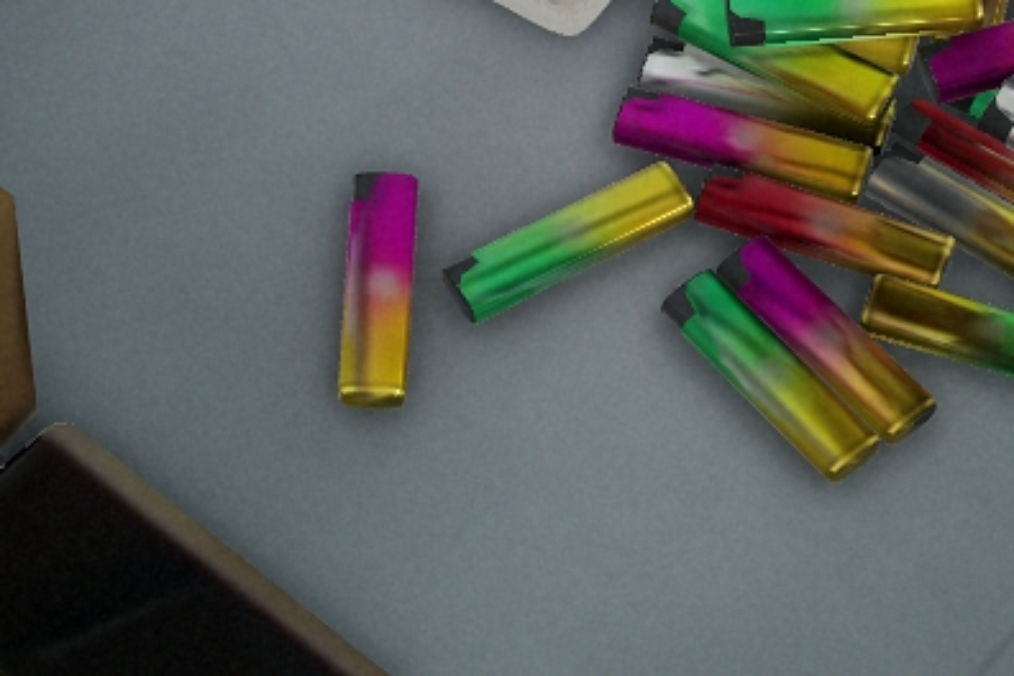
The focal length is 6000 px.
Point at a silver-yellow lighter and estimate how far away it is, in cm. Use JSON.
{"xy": [687, 75], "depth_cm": 190.0}
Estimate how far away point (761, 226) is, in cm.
187.1
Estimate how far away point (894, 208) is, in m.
1.883
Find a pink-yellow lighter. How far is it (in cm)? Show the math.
Position in the image: (869, 393)
Edges: (737, 248), (916, 427)
Size in the image = sqrt((916 - 737)^2 + (427 - 248)^2) = 253 px
Real size: about 8.2 cm
Depth = focal length * real size / size in the image = 6000 * 8.2 / 253 = 194.5 cm
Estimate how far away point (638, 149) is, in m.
1.892
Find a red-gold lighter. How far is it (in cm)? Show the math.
Position in the image: (843, 241)
Edges: (702, 190), (949, 268)
Size in the image = sqrt((949 - 702)^2 + (268 - 190)^2) = 259 px
Real size: about 8.1 cm
Depth = focal length * real size / size in the image = 6000 * 8.1 / 259 = 187.6 cm
